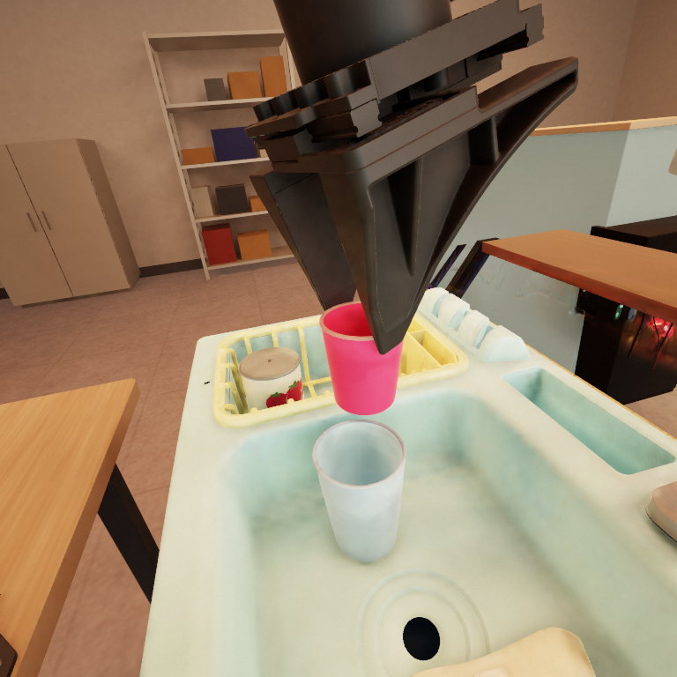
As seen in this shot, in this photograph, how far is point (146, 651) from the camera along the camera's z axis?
0.433 feet

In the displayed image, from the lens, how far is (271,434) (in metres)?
0.231

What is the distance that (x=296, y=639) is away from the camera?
0.594 feet

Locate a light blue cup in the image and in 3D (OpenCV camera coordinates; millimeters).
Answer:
(350, 470), at (7, 81, 229)

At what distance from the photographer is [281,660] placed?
17.4 centimetres

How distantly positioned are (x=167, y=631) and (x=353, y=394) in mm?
116

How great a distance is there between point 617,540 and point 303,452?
164mm

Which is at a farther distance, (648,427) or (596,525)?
(648,427)

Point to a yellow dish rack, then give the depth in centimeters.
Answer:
(230, 420), 23.4 centimeters

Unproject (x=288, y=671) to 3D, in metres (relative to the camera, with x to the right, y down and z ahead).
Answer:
(-0.023, 0.153, 0.170)

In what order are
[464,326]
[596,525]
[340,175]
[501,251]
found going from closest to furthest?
[340,175] → [596,525] → [464,326] → [501,251]

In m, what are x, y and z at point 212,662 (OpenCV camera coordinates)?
(-0.043, 0.112, 0.128)

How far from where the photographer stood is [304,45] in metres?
0.122

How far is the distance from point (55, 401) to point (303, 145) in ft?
1.710

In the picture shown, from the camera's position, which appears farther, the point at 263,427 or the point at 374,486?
the point at 263,427

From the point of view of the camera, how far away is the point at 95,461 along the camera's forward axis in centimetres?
37.3

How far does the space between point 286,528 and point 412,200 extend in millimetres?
208

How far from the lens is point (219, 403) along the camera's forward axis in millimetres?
250

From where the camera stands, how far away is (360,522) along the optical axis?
188 millimetres
